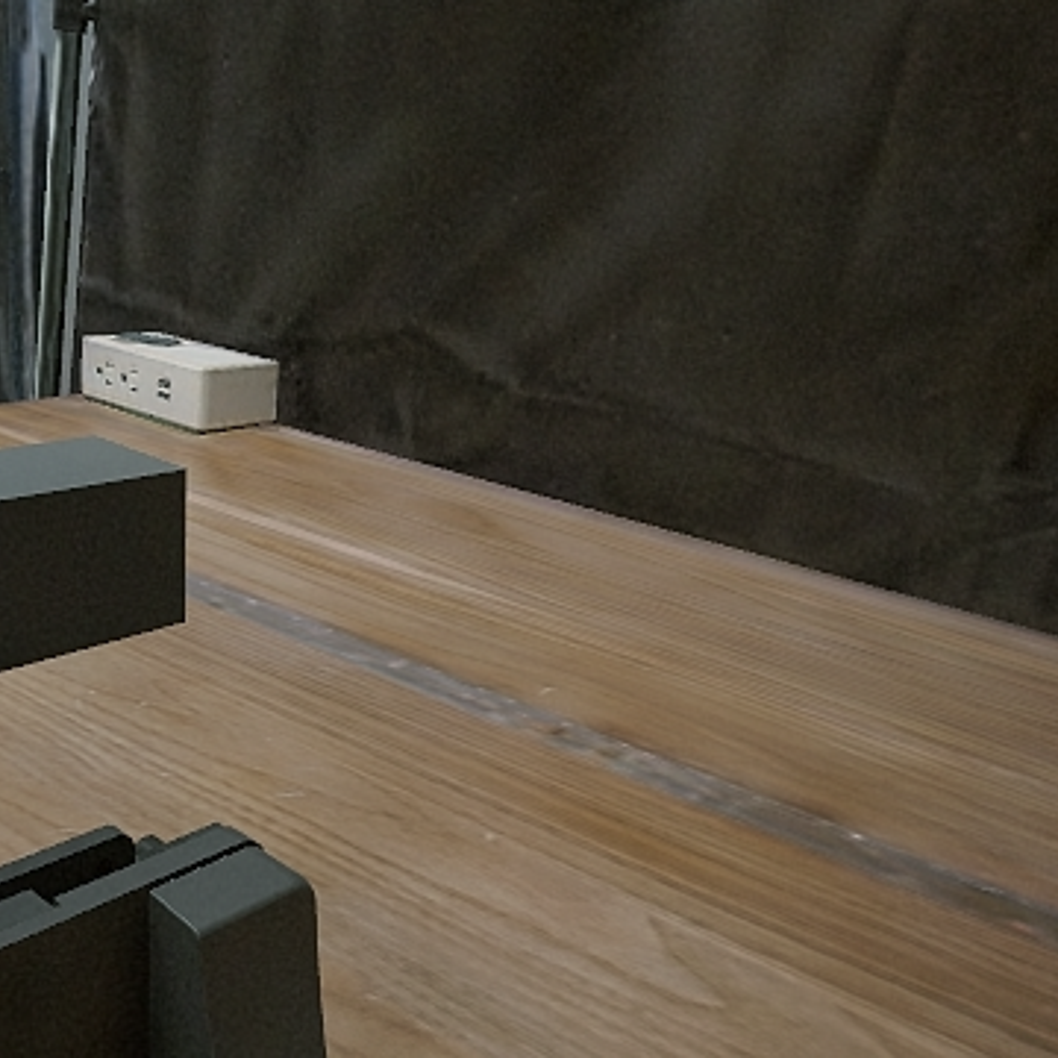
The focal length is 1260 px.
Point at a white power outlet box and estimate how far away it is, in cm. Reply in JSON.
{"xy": [160, 395], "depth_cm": 88.0}
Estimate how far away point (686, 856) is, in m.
0.394
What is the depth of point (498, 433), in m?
0.827
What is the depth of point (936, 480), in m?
0.646
